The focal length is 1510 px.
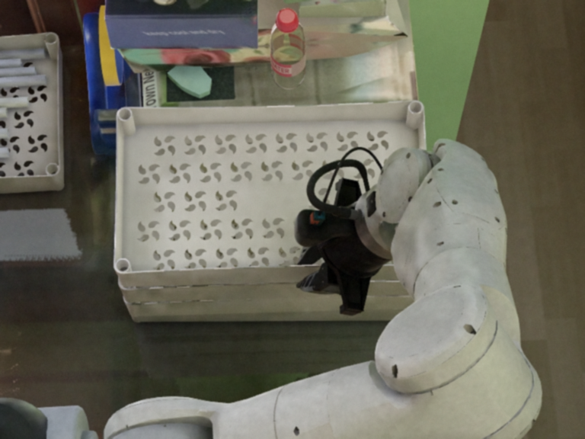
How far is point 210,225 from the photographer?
5.619ft

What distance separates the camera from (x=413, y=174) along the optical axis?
140.9 cm

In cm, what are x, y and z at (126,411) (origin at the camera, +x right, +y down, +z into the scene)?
(-14.2, 16.4, 128.8)

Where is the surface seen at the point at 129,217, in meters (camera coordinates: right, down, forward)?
(-0.186, -0.002, 1.717)

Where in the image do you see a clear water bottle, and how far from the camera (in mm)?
(289, 78), 1787 mm

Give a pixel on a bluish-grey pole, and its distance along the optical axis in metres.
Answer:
[18, 81], 1.944 metres

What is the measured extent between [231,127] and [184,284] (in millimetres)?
199

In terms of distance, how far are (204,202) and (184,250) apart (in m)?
0.063

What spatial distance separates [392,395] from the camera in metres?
1.157

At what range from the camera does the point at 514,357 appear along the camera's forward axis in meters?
1.156

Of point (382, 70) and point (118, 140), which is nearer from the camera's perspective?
point (118, 140)

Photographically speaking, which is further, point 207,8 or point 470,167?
point 207,8

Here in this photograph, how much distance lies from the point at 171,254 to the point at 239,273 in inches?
3.48

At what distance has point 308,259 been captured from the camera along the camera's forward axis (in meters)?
1.659

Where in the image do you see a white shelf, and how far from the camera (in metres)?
[206, 124], 1.760 metres

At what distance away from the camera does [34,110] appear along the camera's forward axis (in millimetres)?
1941

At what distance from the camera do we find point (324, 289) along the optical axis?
62.93 inches

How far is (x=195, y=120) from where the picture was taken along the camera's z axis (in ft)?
5.747

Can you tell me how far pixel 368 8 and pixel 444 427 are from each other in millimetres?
737

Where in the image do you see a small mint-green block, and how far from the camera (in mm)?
(185,78), 1811 mm
